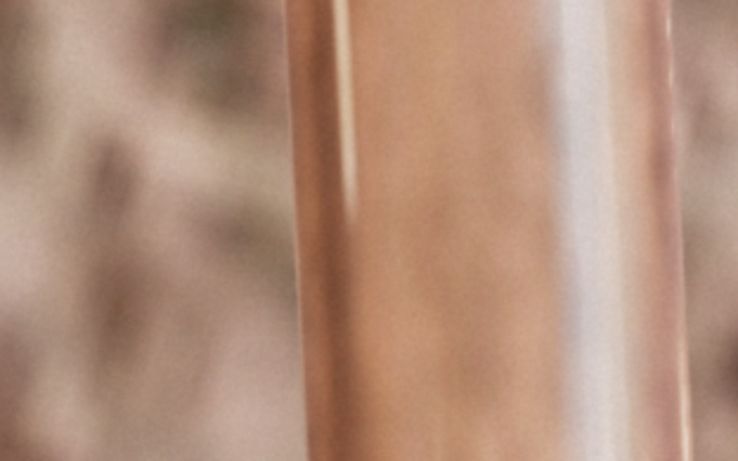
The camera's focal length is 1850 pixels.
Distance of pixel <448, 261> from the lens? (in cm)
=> 9.0
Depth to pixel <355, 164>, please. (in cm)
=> 9.2
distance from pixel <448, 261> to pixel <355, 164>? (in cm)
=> 0.7
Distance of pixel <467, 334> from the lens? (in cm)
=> 9.0
